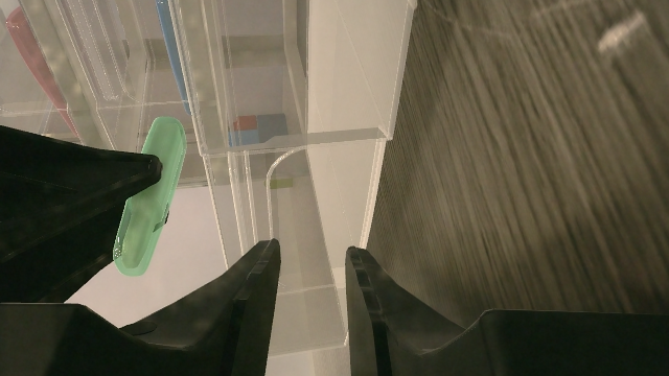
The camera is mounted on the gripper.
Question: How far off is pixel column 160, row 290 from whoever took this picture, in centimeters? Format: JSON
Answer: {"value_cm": 67.0}

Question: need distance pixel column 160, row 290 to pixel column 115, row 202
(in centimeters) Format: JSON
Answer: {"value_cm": 51.0}

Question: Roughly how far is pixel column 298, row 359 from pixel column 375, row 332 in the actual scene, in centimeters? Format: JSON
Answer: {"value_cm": 60.4}

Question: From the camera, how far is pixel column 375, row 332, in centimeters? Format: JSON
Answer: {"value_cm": 8.6}

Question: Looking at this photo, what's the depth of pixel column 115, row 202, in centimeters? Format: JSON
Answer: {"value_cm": 20.3}

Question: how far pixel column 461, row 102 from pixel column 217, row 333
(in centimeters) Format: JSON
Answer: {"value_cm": 7.5}

